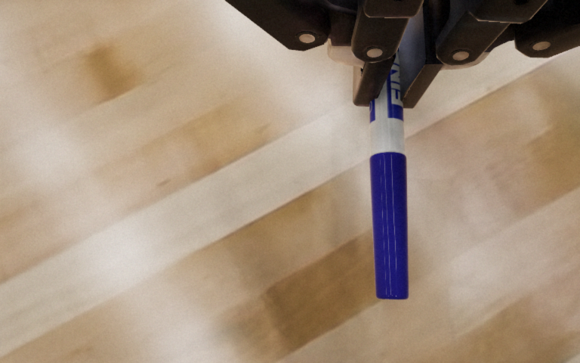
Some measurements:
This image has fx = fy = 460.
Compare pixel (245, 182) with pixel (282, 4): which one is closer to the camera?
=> pixel (282, 4)
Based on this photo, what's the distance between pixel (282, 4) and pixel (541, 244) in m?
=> 0.147 m
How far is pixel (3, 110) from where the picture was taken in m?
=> 0.204 m
